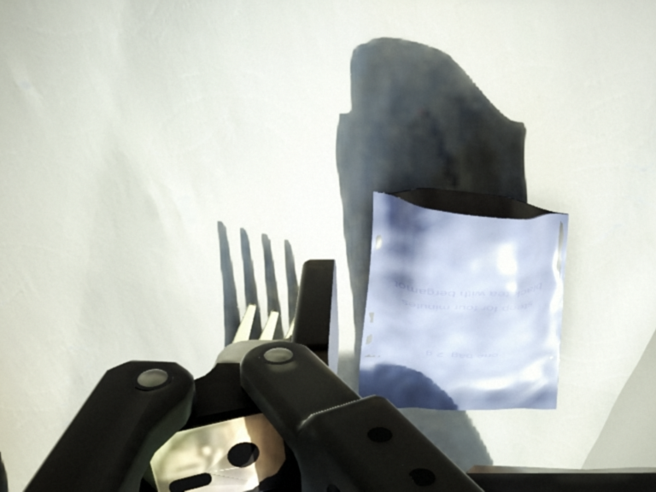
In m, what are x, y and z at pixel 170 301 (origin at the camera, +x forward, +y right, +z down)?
(0.223, -0.045, 0.016)

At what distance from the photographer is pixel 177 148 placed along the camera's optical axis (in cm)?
20.6

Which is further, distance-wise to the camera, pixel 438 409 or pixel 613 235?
pixel 438 409

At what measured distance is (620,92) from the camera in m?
0.193

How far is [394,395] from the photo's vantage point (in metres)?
0.230

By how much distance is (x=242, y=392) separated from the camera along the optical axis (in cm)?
12.1

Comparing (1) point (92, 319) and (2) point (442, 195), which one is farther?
(1) point (92, 319)

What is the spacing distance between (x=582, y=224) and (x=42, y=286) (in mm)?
151

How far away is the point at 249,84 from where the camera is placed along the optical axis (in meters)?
0.198

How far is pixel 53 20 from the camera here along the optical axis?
195 millimetres

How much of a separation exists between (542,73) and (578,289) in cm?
6.1

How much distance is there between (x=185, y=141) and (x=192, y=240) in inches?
1.10

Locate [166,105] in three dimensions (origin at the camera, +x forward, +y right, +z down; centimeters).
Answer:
(20.2, -4.1, -3.6)

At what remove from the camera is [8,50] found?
0.198 meters

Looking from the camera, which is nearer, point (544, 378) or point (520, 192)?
point (520, 192)

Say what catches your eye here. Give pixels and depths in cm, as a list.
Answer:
- blue small wrapper [456,334]: 20.8 cm

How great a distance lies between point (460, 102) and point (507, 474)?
119 millimetres

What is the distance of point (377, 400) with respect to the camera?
0.101 metres
